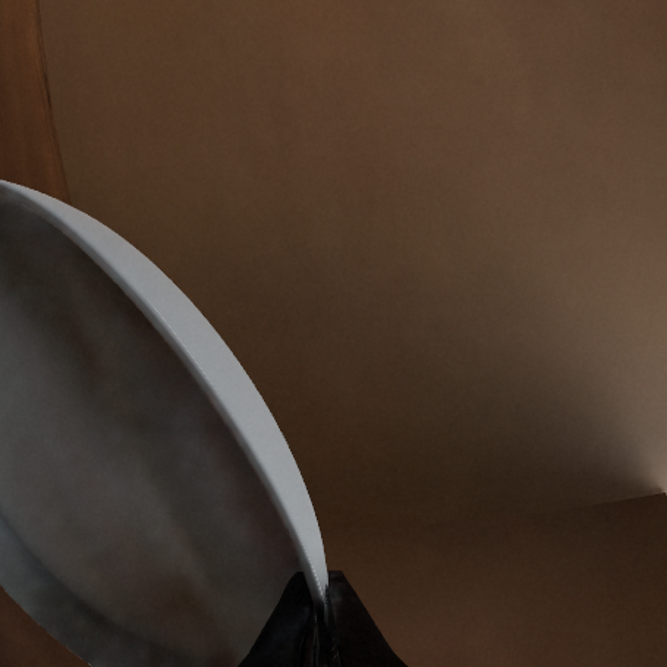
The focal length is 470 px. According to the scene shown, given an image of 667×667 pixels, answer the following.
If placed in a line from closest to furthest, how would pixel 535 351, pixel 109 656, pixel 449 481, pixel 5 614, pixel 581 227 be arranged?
1. pixel 109 656
2. pixel 5 614
3. pixel 581 227
4. pixel 535 351
5. pixel 449 481

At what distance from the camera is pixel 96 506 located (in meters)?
0.118

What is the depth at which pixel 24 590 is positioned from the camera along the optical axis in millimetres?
148

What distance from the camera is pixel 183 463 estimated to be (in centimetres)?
9.7

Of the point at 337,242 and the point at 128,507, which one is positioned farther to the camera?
the point at 337,242

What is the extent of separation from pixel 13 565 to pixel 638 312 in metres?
0.552

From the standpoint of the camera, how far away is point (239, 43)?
0.991 feet

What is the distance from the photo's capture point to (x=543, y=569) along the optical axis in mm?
489

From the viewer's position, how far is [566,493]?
0.546 m

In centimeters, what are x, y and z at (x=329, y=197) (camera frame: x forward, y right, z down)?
(36.4, -0.3, -11.0)

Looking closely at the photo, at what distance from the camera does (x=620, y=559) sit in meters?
0.486

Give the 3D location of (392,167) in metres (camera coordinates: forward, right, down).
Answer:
(0.355, 0.047, -0.133)

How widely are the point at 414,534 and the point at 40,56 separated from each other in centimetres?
64.6

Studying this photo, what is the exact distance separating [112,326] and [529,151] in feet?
1.200

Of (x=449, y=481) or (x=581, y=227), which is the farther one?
(x=449, y=481)

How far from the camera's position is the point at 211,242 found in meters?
0.377

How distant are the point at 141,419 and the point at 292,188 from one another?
0.968ft

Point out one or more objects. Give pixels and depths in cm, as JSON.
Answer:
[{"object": "plate", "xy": [81, 381], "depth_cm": 10.1}]
